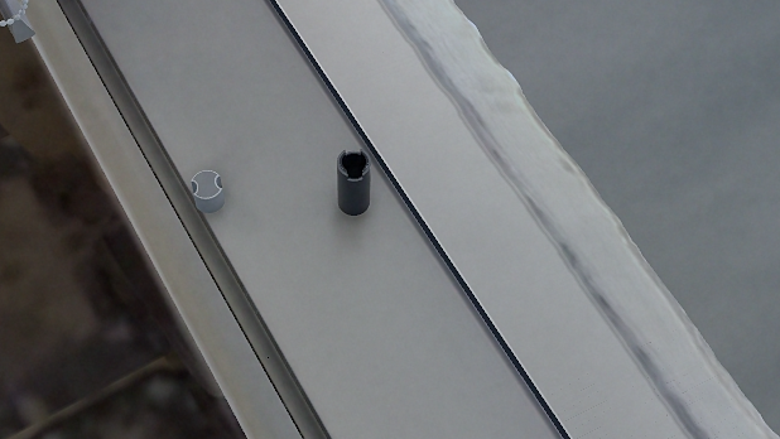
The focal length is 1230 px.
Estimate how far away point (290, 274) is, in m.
0.87
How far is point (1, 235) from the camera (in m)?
2.06
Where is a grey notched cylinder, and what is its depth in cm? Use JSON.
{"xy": [208, 183], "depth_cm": 88.3}
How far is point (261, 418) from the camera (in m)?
1.50
